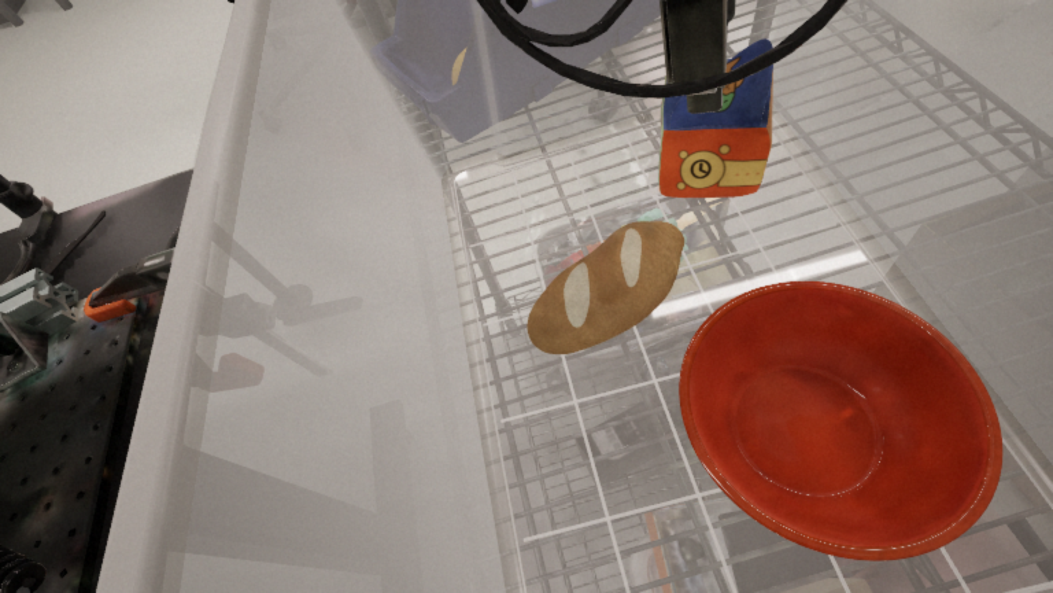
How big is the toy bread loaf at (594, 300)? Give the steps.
True span ≈ 13.9 cm
Endpoints: (534, 347), (682, 234)
Apparent span = √((682 − 534)² + (347 − 234)²) = 186 px
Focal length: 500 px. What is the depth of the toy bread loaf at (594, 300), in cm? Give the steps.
Distance = focal length × true span / apparent span = 500 × 13.9 / 186 = 37.4 cm
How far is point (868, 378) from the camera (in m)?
0.324
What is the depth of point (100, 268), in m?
0.492
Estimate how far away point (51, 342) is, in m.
0.439
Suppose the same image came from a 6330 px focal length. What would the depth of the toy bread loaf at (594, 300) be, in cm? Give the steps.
Distance = focal length × true span / apparent span = 6330 × 13.9 / 186 = 473.0 cm
